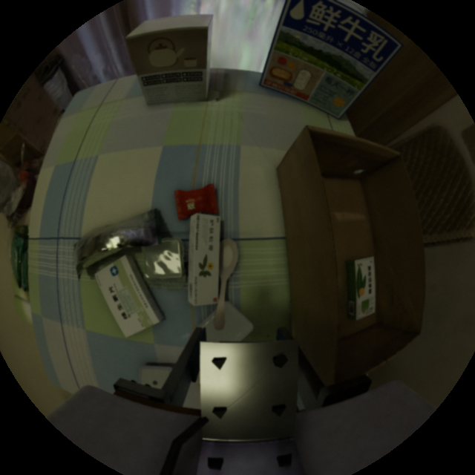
> Must the jaws be moved left so they line up with the green white medicine box at (358, 279)?
no
> Identify whether the white medicine tablet box at (126, 283) is left or right of the gripper in the image.
I'm going with left.
> how much left or right till im lined up with the teapot picture box at (170, 65)
122 millimetres left, approximately.
> how far left-right is the silver foil pouch relative to the hand
Around 179 millimetres left.
> Which way, and how far, should the hand shift sideways to be centered on the white ointment box at (205, 257)?
47 millimetres left or so.
> Give the lateral move that would center the gripper on the red snack packet at (194, 206).
69 millimetres left.
